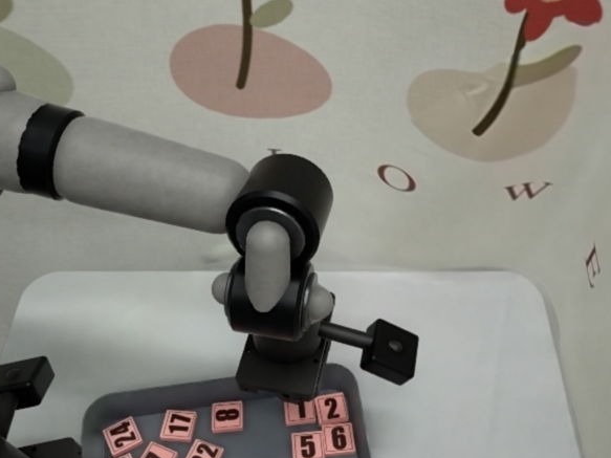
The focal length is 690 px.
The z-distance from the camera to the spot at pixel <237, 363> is 0.74 metres.
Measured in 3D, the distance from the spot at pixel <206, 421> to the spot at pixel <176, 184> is 0.33 metres.
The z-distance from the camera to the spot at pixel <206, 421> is 0.69 metres.
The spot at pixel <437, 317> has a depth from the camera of 0.78 metres.
